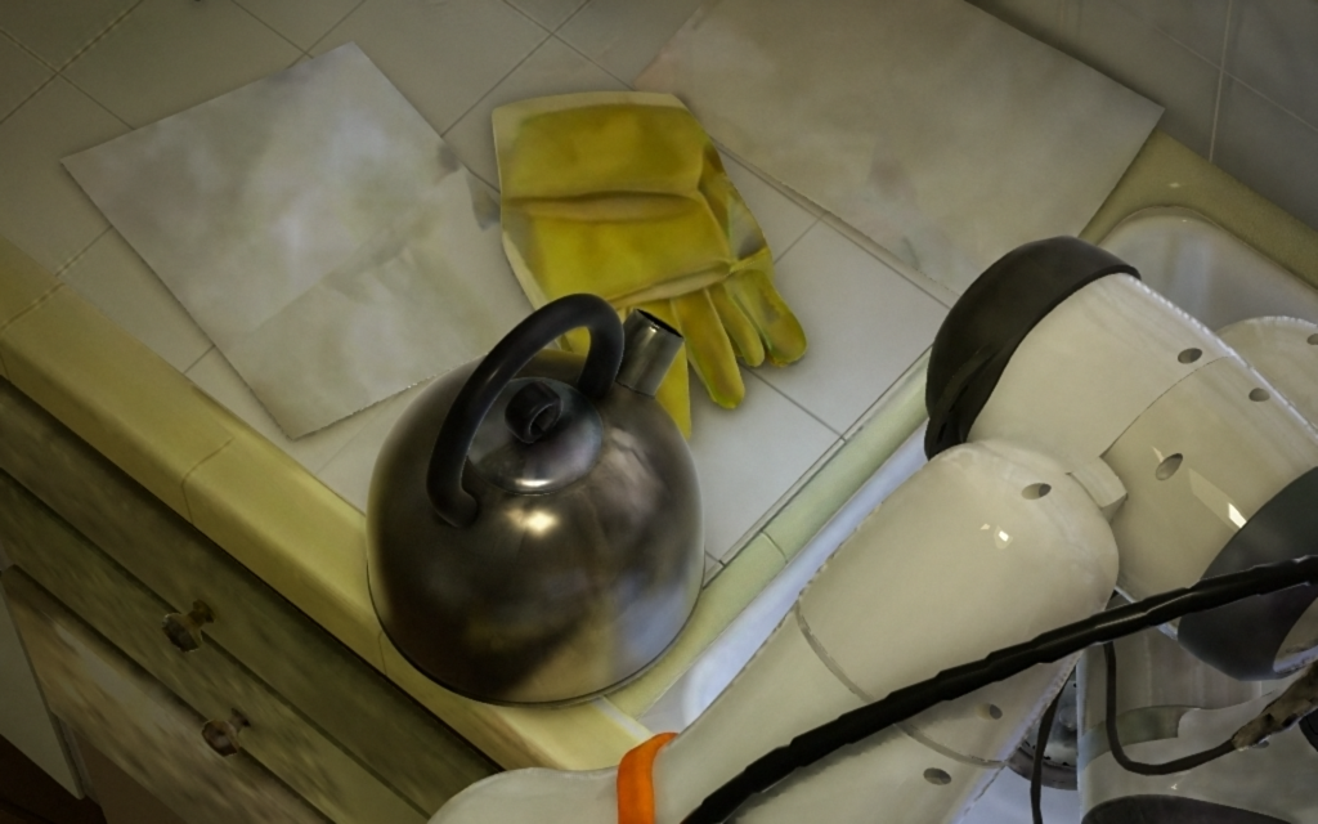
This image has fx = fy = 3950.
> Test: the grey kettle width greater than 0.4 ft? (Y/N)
Y
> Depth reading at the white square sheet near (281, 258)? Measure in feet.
7.8 ft
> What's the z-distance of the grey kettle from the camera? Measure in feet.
7.0 ft
